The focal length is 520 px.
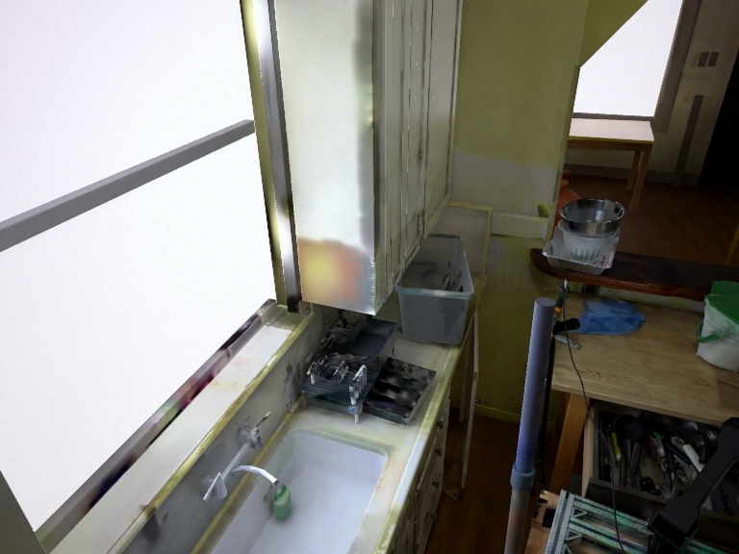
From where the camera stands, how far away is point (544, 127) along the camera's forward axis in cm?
205.2

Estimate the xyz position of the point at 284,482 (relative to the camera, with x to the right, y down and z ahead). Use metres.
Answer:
(-0.268, 0.646, 1.631)

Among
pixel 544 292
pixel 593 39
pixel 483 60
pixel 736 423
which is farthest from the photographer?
pixel 544 292

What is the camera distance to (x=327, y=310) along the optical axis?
6.051 ft

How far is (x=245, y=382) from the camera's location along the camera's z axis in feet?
4.677

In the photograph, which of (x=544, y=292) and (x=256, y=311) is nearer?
(x=256, y=311)

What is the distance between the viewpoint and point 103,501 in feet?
3.627

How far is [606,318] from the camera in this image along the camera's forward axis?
6.728ft

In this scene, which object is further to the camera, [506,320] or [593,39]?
[506,320]

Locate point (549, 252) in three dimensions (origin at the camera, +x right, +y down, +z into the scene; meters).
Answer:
(0.764, -0.104, 2.196)

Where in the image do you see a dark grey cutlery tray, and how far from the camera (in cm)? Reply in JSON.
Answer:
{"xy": [402, 394], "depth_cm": 172.2}

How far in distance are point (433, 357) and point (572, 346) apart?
20.70 inches

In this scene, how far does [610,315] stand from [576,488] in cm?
72.8

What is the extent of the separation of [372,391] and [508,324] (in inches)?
41.16

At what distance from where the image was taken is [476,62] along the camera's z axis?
2.028 m

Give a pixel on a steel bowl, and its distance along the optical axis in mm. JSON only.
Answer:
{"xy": [578, 219], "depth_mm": 2223}

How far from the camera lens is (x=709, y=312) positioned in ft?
5.810

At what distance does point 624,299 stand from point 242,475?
1707 millimetres

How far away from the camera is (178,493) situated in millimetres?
1181

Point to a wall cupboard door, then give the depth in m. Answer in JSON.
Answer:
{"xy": [396, 146], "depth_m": 1.473}

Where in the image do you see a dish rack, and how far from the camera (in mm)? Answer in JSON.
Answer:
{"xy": [341, 371], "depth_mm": 1701}
